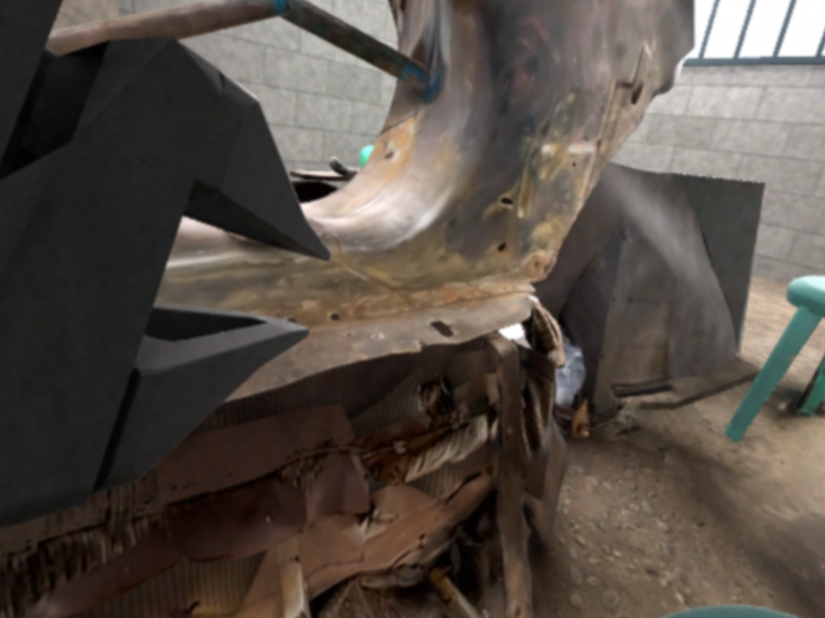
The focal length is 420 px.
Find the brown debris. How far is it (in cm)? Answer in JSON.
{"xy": [452, 442], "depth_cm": 53.3}
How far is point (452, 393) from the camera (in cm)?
53.1
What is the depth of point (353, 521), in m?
0.53
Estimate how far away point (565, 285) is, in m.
0.90
